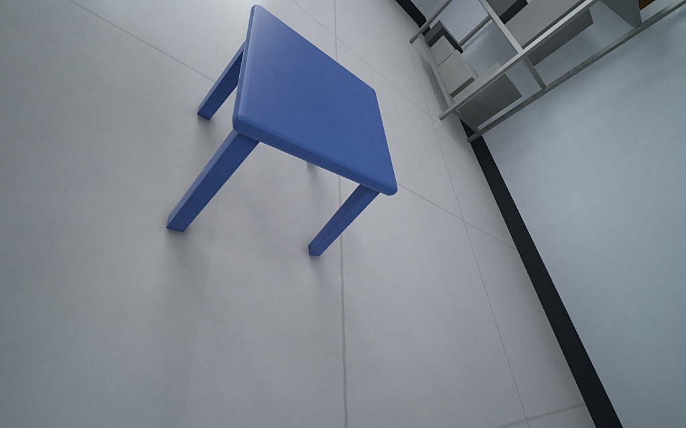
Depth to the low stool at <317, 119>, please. 38.3 cm.
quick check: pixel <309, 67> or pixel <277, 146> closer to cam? Pixel <277, 146>.
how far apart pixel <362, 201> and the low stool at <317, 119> 16.7 cm.
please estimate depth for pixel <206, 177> 37.0 cm.
